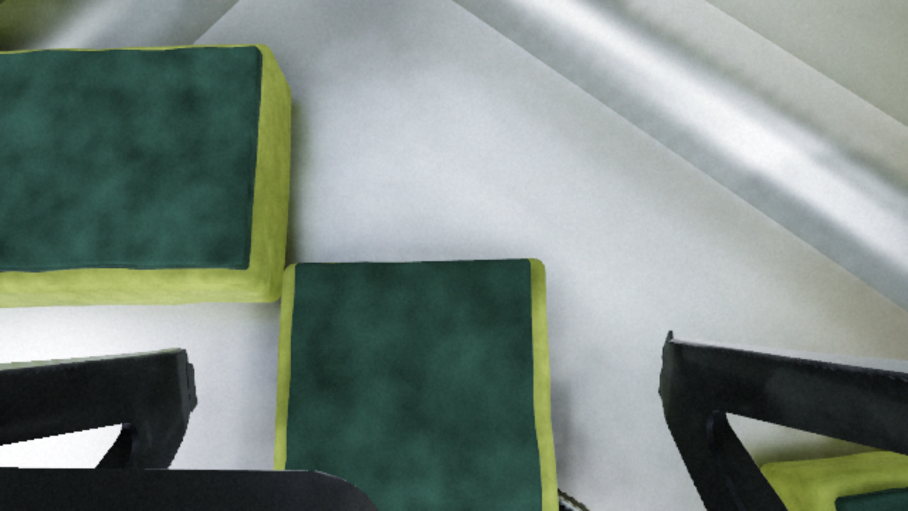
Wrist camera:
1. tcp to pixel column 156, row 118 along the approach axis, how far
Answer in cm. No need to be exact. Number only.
5
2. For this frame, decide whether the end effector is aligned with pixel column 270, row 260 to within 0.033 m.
Nope.
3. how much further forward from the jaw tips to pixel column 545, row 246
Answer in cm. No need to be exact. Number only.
6
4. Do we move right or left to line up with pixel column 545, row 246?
right
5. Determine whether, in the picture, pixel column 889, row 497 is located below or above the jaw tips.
Below.
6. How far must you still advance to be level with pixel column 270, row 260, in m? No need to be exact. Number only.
0.04
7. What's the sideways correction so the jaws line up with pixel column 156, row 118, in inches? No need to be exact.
3 to the left
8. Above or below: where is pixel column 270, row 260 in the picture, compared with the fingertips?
Above.
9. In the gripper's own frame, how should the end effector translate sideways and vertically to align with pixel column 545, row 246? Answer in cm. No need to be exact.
3 to the right, then 1 up
